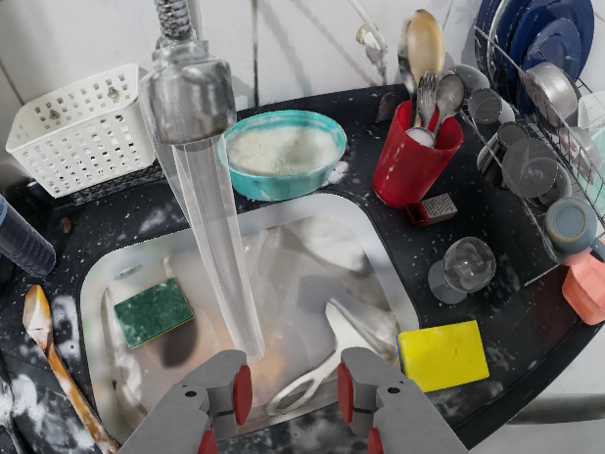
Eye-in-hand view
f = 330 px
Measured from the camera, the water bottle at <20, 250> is 11.4 inches away.
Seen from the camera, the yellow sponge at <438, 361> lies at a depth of 13.0 inches.
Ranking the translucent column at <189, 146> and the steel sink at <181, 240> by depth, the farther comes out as the steel sink.
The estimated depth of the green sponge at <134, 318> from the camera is 15.6 inches.
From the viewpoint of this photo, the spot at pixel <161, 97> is 4.9 inches away.
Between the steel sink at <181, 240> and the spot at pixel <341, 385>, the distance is 13.3 inches.
